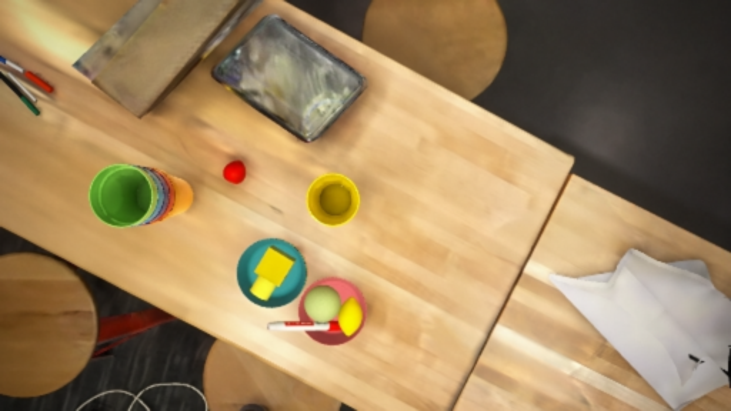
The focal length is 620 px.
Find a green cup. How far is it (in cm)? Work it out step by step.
Pixel: (120, 194)
Edges: (88, 196), (158, 196)
Apparent span = 158 - 88 = 70 px
Actual span: about 9.7 cm
Distance from the camera = focal length * actual span / apparent span = 620 * 9.7 / 70 = 85.9 cm
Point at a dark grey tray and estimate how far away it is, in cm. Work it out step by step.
Pixel: (317, 84)
Edges: (241, 42), (341, 114)
Apparent span = sqrt((341 - 241)^2 + (114 - 42)^2) = 123 px
Actual span: about 21.2 cm
Distance from the camera = focal length * actual span / apparent span = 620 * 21.2 / 123 = 106.9 cm
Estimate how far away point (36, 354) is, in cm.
143.0
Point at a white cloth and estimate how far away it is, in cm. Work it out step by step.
Pixel: (663, 303)
Edges: (616, 350), (706, 265)
Apparent span = sqrt((706 - 616)^2 + (350 - 265)^2) = 124 px
Actual span: about 22.6 cm
Distance from the camera = focal length * actual span / apparent span = 620 * 22.6 / 124 = 113.0 cm
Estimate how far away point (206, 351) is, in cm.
212.3
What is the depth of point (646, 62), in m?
2.140
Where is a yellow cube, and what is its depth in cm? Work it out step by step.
Pixel: (283, 264)
Edges: (266, 279), (283, 251)
Apparent span = sqrt((283 - 266)^2 + (279 - 251)^2) = 33 px
Actual span: about 5.7 cm
Distance from the camera = focal length * actual span / apparent span = 620 * 5.7 / 33 = 107.1 cm
